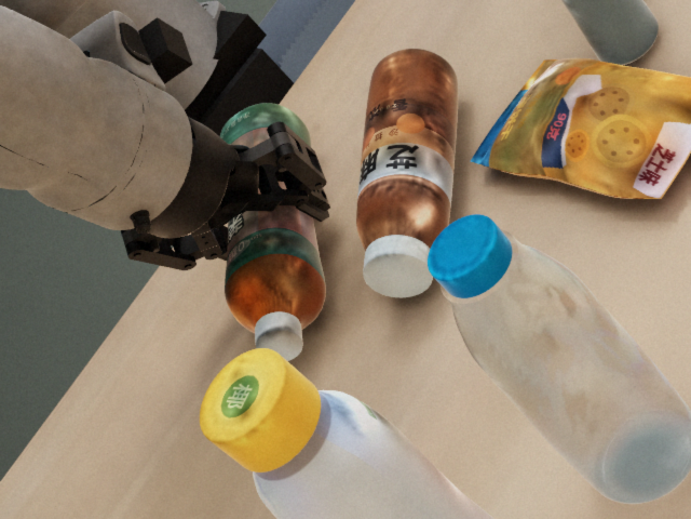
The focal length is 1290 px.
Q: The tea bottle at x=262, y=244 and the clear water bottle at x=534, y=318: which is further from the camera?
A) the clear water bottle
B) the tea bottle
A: B)
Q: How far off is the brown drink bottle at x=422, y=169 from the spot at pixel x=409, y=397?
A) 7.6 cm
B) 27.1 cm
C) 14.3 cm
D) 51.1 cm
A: C)
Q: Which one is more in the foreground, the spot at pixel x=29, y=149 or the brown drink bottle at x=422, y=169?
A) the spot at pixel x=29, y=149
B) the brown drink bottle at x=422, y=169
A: A)
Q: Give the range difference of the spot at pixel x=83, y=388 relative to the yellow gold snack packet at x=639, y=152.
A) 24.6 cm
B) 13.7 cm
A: A)
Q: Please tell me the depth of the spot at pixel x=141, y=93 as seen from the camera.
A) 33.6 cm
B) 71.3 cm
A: B)
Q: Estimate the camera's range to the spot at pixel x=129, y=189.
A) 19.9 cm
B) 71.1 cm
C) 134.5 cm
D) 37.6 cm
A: B)
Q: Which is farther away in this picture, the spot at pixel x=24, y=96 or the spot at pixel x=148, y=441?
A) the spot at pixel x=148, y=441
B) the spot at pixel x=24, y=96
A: A)
